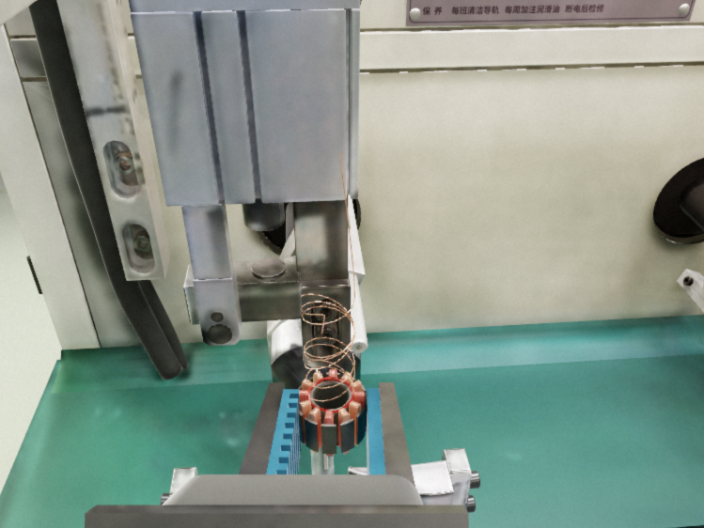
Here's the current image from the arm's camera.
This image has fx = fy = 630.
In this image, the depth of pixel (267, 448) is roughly 0.13 m.
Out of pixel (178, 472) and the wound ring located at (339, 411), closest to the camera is the wound ring located at (339, 411).
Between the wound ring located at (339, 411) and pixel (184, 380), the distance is 0.32 m.
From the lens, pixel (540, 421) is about 0.42 m away.
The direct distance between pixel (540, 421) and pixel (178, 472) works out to 0.27 m.
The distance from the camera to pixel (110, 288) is 0.43 m.
